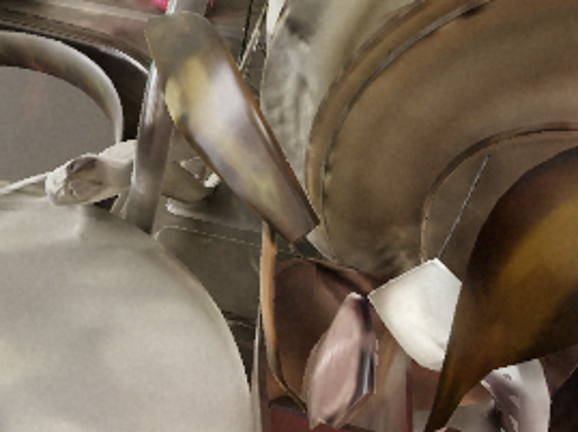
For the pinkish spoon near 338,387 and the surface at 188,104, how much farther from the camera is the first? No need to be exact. 0.04 metres
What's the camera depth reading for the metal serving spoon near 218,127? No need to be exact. 0.11 metres
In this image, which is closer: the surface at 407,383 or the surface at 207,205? The surface at 407,383
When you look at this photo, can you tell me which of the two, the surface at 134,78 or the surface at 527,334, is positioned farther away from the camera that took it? The surface at 134,78
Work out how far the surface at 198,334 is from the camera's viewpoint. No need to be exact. 0.21 metres
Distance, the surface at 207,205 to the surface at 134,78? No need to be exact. 0.19 metres
